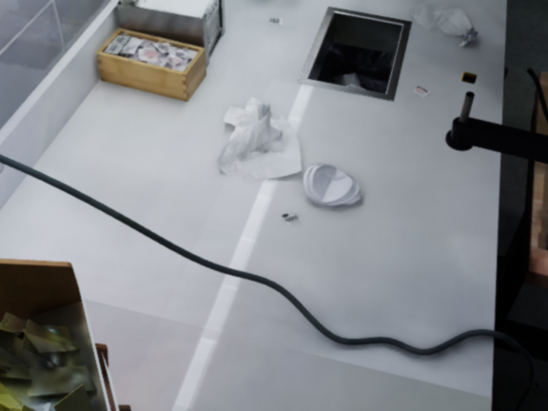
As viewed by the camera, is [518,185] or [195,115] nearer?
[195,115]

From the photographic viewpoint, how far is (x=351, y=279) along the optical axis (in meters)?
0.960

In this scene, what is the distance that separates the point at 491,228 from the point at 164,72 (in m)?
0.624

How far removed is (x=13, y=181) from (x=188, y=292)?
1.138 ft

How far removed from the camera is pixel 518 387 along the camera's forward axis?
179.1cm

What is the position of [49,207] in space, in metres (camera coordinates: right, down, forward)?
(-0.346, 0.004, 1.039)

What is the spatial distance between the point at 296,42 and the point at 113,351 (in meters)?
0.766

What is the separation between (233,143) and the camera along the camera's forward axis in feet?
3.648

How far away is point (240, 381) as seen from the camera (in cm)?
84.6

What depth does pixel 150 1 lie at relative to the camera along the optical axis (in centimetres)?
125.5

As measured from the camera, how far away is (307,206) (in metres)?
1.055

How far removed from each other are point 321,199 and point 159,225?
10.03 inches

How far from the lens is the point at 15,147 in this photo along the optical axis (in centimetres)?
103.6

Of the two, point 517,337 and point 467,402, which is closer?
point 467,402

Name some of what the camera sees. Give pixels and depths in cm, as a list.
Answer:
- white crumpled napkin (234, 156): 111.2 cm
- cord (303, 311): 87.7 cm
- metal napkin holder (174, 29): 124.4 cm
- white folded lid (339, 185): 106.5 cm
- white crumpled paper (440, 15): 144.2 cm

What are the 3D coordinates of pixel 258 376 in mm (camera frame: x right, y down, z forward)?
(-20, 219, 852)

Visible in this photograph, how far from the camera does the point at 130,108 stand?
1.206 m
